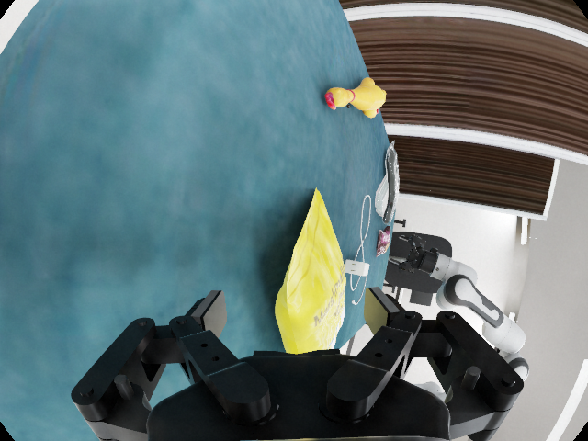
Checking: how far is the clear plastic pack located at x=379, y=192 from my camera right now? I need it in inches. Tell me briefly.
Depth: 27.6 in.
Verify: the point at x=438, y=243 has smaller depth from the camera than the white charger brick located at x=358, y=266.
no
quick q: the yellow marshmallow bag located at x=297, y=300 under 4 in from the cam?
no
